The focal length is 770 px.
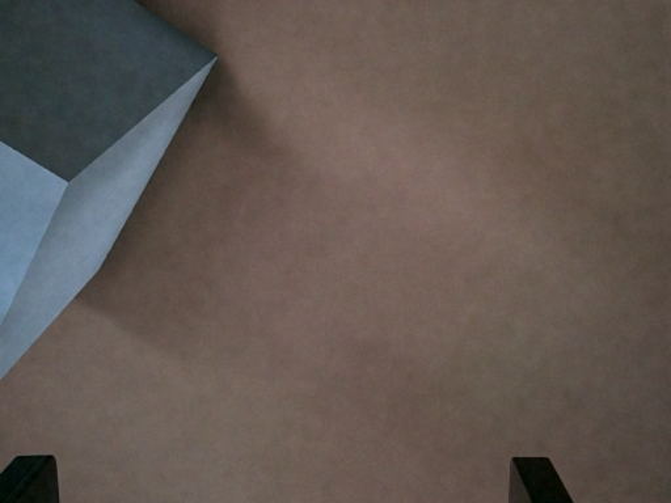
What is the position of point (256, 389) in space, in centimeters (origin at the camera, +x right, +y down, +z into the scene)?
(-2.9, 5.1, 28.7)

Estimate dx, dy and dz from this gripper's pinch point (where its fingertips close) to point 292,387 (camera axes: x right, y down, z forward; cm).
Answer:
(-0.6, 0.4, 12.3)

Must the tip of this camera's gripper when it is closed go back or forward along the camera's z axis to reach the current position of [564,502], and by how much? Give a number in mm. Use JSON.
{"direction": "back", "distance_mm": 34}

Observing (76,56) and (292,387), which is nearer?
(76,56)

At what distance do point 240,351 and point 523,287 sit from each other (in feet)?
0.336

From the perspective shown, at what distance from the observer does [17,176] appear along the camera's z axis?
0.149 metres

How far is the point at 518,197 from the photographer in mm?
232

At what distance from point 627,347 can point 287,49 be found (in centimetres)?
14.4

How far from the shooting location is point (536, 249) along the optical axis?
24.0cm

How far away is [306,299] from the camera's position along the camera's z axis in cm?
26.3

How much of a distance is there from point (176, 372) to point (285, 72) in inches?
4.91

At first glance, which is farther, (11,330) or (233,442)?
(233,442)

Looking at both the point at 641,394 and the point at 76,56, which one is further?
the point at 641,394

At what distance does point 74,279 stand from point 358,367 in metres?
0.101

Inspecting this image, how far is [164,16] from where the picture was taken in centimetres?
22.2

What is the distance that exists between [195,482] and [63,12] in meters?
0.198

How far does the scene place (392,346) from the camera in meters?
0.267

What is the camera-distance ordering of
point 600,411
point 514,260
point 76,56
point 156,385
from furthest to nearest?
1. point 156,385
2. point 600,411
3. point 514,260
4. point 76,56

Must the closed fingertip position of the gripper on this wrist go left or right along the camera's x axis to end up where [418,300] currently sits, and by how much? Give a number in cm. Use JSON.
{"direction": "right", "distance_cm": 3.7}

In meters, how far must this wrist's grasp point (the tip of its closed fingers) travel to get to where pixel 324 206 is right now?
0.103

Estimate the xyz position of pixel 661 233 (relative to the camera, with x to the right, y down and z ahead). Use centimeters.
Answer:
(9.7, -0.5, 23.1)

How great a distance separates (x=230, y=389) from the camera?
289 millimetres

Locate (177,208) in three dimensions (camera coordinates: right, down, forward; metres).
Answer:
(-0.052, -0.014, 0.254)

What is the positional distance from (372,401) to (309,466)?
44mm

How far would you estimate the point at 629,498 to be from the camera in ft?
0.930

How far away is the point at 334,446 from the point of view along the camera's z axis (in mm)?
294

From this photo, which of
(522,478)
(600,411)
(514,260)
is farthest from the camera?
(600,411)
